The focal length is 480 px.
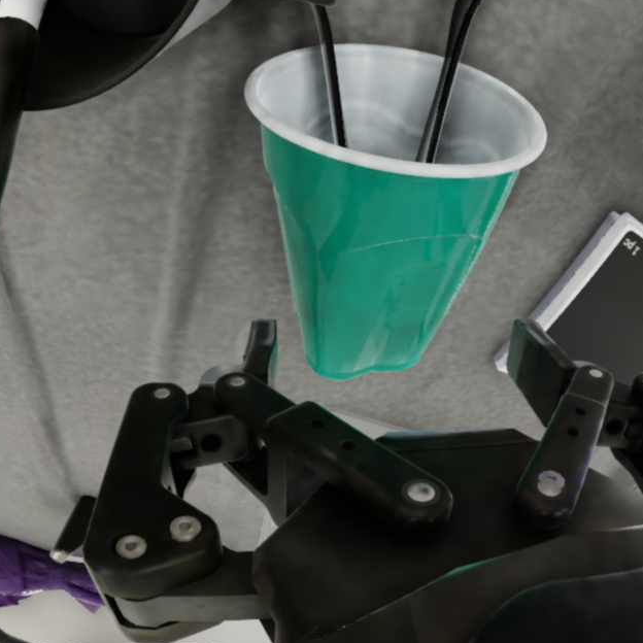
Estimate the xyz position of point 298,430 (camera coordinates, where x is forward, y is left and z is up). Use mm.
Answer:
(95, 5, -22)

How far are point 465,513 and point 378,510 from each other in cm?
1.7

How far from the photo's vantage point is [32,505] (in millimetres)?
427

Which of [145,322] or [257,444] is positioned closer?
[257,444]

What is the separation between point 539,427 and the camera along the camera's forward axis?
1.145 feet

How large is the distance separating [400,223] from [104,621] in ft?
2.318

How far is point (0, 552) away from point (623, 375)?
700mm

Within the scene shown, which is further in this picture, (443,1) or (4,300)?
(4,300)

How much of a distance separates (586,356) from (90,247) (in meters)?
0.297

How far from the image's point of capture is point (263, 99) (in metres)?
0.145

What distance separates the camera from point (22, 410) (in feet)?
1.038

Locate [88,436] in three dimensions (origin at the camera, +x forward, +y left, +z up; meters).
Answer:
(0.334, 0.178, -0.091)

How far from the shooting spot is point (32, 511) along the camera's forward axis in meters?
0.438

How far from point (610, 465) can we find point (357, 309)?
1.318 feet

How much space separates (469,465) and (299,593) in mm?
45

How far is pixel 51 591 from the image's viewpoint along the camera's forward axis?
565mm

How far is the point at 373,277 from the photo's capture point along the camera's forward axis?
0.149 m

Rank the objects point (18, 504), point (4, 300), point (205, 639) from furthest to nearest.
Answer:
point (205, 639)
point (18, 504)
point (4, 300)

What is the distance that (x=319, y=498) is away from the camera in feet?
0.285

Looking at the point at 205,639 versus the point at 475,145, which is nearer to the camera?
the point at 475,145

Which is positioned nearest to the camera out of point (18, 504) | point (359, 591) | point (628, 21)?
point (359, 591)

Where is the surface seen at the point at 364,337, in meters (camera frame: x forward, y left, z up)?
(0.180, -0.016, -0.006)

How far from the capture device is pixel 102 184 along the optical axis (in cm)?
20.4
